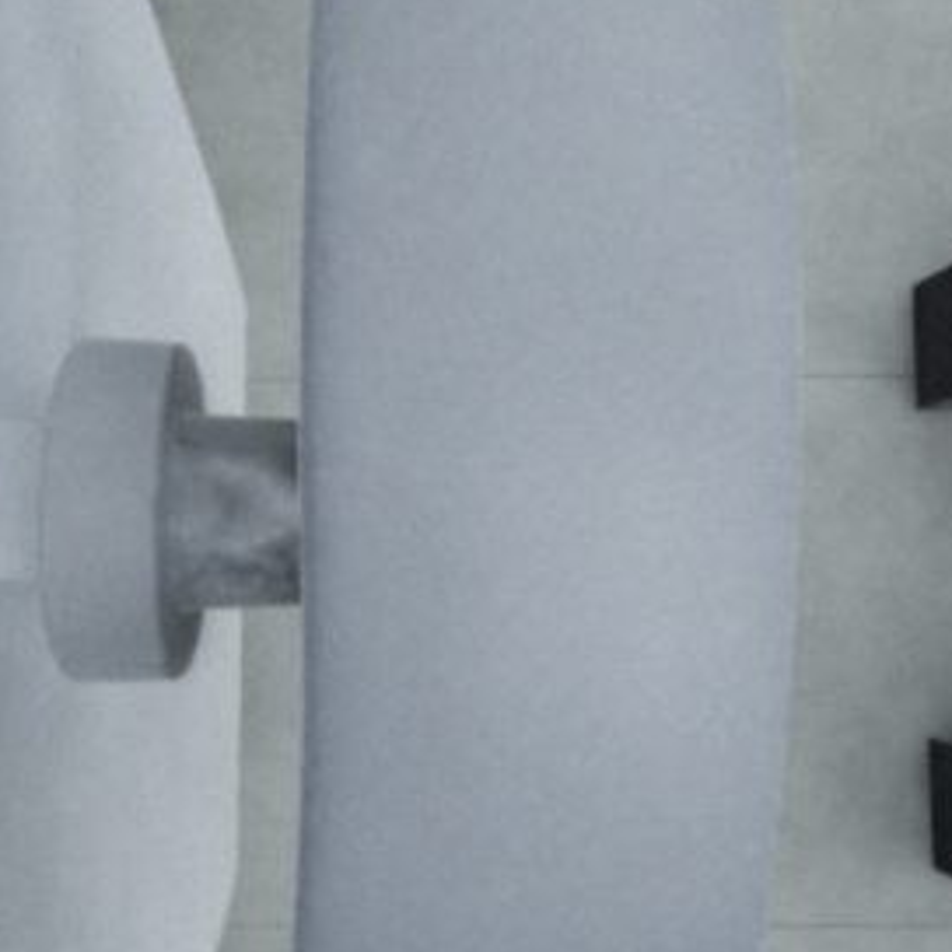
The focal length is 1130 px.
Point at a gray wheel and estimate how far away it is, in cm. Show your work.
Pixel: (558, 901)
Opposite edges: (298, 510), (797, 519)
Span in pixels = sqrt((797 - 298)**2 + (519 - 510)**2) = 499 px
Actual span ~ 3.8 cm
Depth = focal length * actual span / span in pixels = 1130 * 3.8 / 499 = 8.6 cm
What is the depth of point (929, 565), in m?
1.244
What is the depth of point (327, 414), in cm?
8.7
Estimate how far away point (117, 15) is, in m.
0.519
